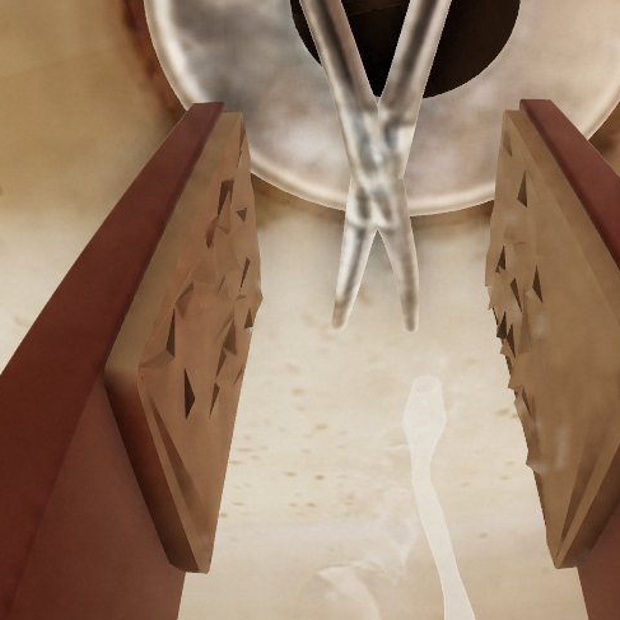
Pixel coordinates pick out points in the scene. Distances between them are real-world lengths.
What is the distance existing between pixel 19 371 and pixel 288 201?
5.4 cm

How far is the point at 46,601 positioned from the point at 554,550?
0.037 m

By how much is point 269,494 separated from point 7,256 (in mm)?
72

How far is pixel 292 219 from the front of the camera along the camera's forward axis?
8.4cm

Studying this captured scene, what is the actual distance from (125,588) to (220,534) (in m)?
0.114

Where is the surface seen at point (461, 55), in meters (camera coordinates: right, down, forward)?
(0.017, -0.029, 0.067)

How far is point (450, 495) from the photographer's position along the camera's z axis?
129 mm

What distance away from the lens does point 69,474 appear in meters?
0.029

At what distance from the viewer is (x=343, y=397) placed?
0.355ft

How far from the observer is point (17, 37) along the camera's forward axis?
6.7 centimetres

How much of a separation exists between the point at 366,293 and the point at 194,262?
5.0cm

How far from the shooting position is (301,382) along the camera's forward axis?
10.6cm

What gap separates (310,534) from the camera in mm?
139

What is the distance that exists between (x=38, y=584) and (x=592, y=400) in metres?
0.032

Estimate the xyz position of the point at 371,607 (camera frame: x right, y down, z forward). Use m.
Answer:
(0.013, 0.069, 0.138)

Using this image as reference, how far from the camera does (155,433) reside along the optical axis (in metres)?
0.037

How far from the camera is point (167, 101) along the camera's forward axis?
73mm

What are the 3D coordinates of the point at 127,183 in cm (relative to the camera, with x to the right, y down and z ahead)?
(-2.4, -1.6, 8.1)
